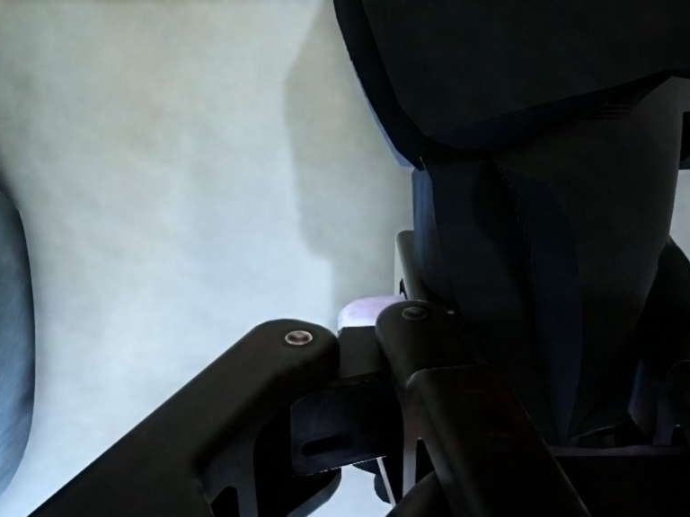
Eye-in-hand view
Q: Length of the straight line joining the point at [260, 78] and the point at [628, 117] (millimeters)? Just the number.
A: 88
Q: Which has the lower depth value, the point at [628, 117] or the point at [221, 344]?
A: point at [628, 117]
Q: Is the point at [76, 456] more in the foreground than the point at [260, 78]?
A: no
Q: Depth estimate for the point at [637, 230], please. In millimeters, please. Just the number.
A: 108
Q: Depth to the point at [359, 442], please. In millimeters, please. Just the number.
A: 122
